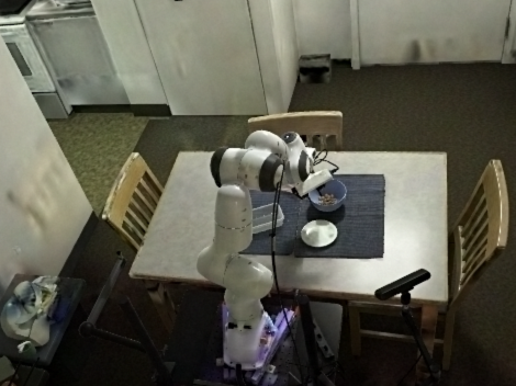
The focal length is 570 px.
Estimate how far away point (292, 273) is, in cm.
216.5
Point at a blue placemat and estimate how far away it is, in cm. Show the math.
Pixel: (352, 226)
Endpoints: (298, 216), (384, 216)
Size in pixels = 384 − 298 = 86 px
Physical size ≈ 33.1 cm
Depth = focal length × physical size ÷ size in pixels = 570 × 33.1 ÷ 86 = 219.4 cm
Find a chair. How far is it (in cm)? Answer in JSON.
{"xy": [497, 217], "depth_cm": 197.0}
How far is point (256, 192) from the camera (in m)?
2.50
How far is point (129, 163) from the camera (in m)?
2.62
